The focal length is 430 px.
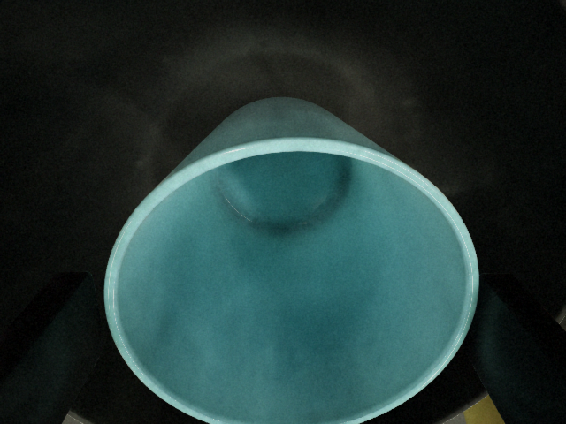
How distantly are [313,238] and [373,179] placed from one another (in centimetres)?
4.0

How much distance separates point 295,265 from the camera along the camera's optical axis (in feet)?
0.517

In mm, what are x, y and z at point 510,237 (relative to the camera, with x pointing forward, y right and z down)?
(141, 74, 8)

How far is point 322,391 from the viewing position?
11.5 centimetres

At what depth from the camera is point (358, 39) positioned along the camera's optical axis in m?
0.140

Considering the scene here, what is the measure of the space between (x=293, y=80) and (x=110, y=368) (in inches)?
4.69

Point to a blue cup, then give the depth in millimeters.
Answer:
(311, 266), 155 millimeters

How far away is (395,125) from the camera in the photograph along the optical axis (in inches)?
6.20

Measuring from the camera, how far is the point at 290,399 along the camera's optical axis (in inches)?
4.51

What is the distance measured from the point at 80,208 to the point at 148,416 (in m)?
0.076

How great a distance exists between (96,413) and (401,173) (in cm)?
12.5

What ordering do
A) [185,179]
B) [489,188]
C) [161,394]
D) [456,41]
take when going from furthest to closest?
[489,188], [456,41], [161,394], [185,179]

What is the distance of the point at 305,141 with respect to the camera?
73 mm

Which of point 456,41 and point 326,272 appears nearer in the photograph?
point 456,41

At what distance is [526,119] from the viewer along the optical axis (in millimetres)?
122

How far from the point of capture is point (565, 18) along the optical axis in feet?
0.289

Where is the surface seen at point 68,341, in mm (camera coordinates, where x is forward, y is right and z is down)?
(85, -42, 25)

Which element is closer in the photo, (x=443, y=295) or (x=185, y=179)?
(x=185, y=179)
